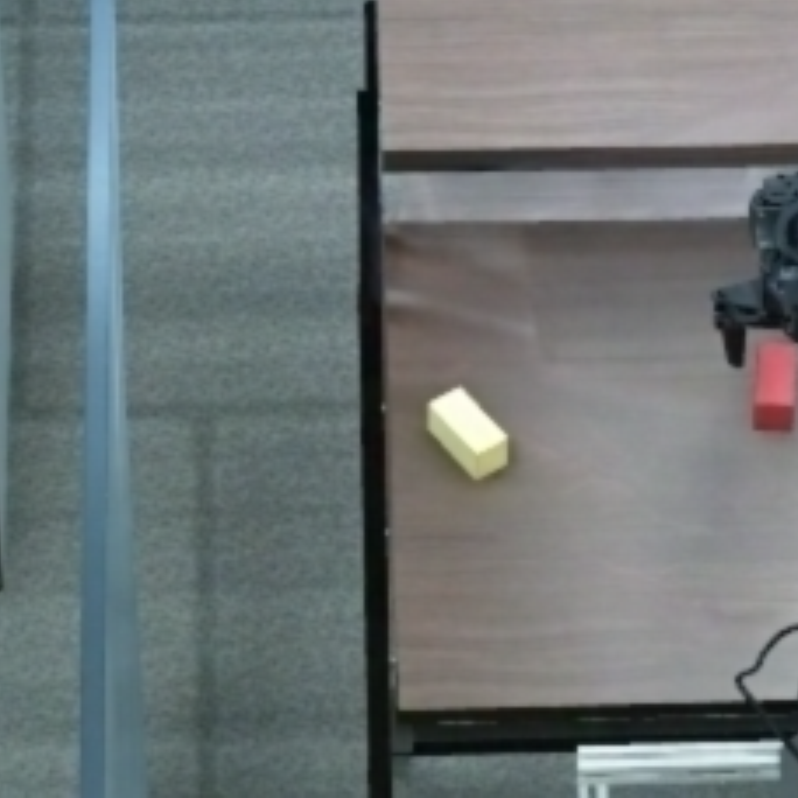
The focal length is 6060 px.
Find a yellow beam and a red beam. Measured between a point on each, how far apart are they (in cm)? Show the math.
Yellow beam: at (481, 435), depth: about 436.1 cm
Red beam: at (785, 362), depth: about 441.3 cm
Offset across the image: about 22.7 cm
Depth offset = 441.3 - 436.1 = 5.2 cm
Straight-line distance = sqrt(offset across the image^2 + depth offset^2) = sqrt(22.7^2 + 5.2^2) = 23.3 cm
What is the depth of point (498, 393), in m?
4.428
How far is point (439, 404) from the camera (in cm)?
438.1
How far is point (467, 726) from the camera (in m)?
4.993
